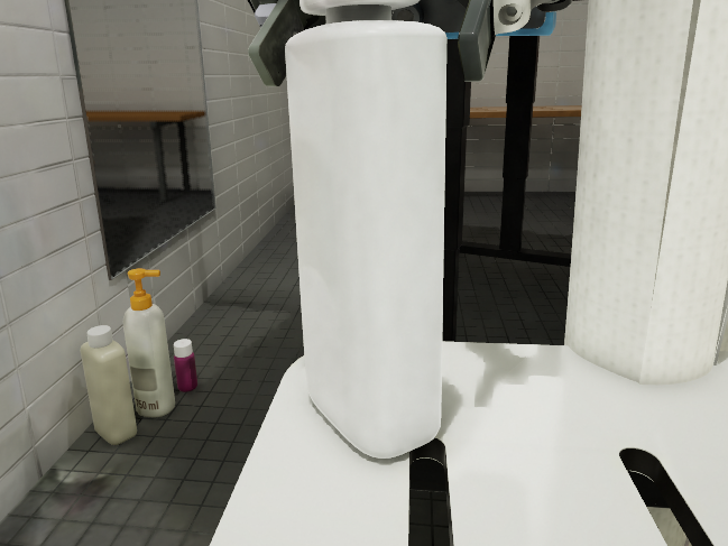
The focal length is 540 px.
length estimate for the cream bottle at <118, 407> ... 22 centimeters
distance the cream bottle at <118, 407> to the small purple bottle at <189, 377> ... 19 centimeters
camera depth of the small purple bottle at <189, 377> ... 114 centimeters
